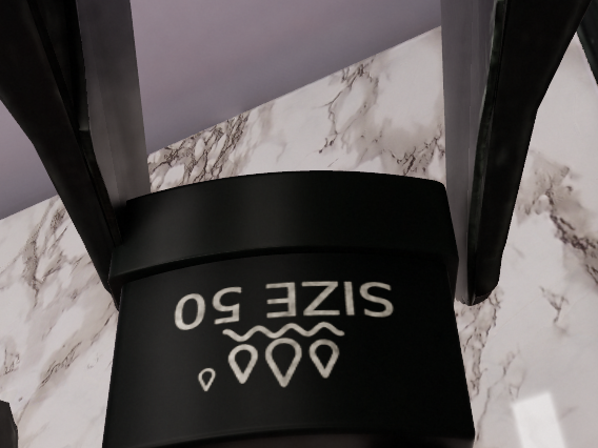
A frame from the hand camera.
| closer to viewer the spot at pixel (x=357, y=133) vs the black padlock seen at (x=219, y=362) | The black padlock seen at (x=219, y=362). |
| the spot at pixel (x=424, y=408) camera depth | 11.8 centimeters. |
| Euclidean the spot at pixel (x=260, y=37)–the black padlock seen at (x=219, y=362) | 64.0 centimeters. |
